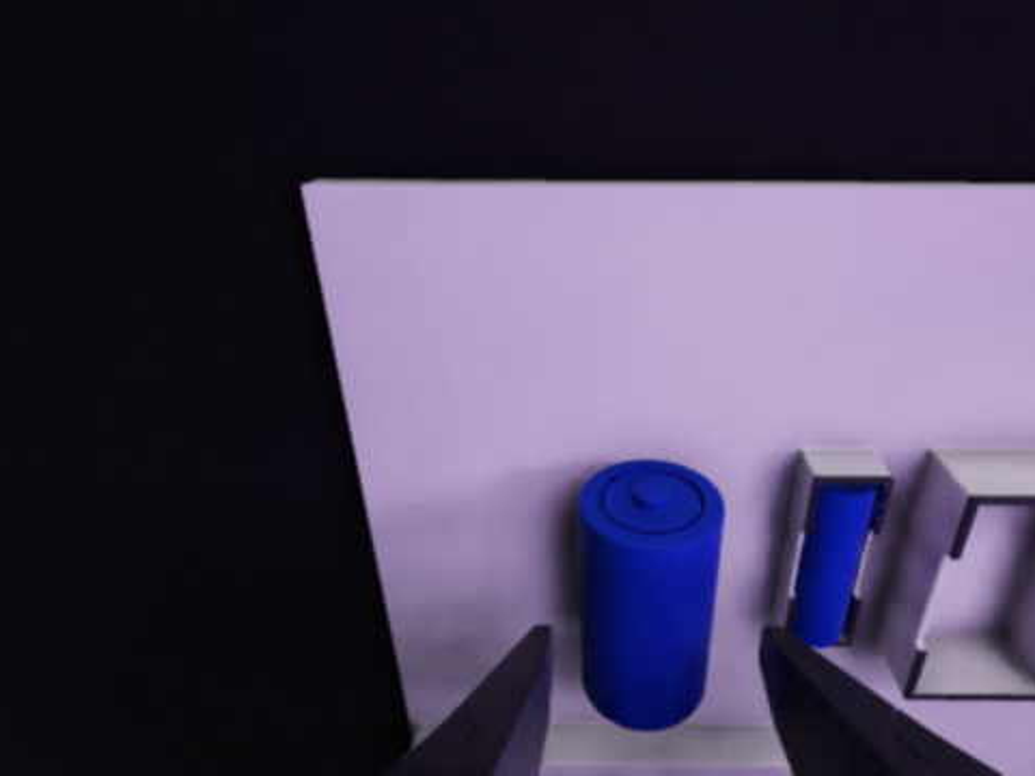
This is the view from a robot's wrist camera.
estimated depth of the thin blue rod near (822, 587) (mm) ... 154
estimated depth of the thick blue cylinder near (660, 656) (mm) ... 139
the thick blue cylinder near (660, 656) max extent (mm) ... 65
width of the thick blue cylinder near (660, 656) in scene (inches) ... 1.2
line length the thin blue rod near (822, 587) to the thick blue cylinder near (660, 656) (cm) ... 4.6
